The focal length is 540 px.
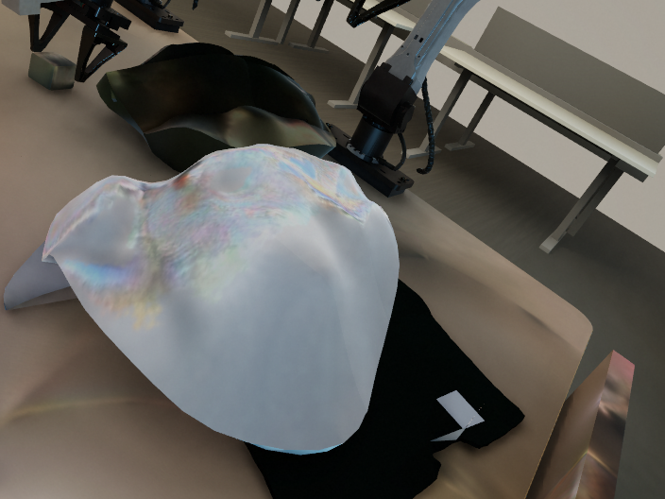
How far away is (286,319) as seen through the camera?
1.239 feet

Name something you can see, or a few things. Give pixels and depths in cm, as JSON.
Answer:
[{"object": "small grey-green block", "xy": [47, 64], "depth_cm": 68.2}]

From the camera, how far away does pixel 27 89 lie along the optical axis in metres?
0.676

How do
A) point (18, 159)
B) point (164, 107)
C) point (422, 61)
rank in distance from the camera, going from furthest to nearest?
point (422, 61)
point (164, 107)
point (18, 159)

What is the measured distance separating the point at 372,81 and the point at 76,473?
706 millimetres

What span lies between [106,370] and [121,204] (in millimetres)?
120

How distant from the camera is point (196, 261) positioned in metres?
0.376

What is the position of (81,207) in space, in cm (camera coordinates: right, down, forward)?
(-17.9, -3.0, 38.6)

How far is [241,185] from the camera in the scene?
418mm

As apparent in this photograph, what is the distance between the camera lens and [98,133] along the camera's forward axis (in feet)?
2.175

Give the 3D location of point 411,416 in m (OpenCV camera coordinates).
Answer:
(0.071, 0.150, 0.485)

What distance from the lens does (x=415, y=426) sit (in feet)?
1.562

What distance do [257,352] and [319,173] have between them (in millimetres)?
187

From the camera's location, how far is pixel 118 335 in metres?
0.356

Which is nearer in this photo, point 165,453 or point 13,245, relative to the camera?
point 165,453

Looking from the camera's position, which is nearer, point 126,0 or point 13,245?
point 13,245

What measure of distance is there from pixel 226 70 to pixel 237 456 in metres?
0.502

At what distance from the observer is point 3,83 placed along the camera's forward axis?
2.170ft
